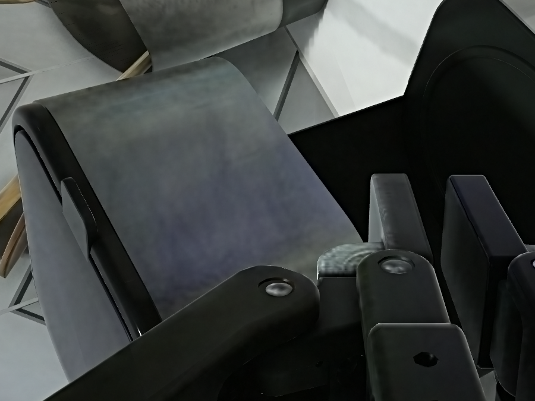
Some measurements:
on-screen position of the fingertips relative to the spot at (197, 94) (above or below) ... below
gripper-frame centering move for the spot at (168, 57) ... left: 10.0 cm, down: 5.6 cm
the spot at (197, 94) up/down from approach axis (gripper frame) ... down: 1.4 cm
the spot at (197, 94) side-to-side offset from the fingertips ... left: 6.0 cm
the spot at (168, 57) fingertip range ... 36.3 cm
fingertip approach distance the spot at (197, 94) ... 13.2 cm
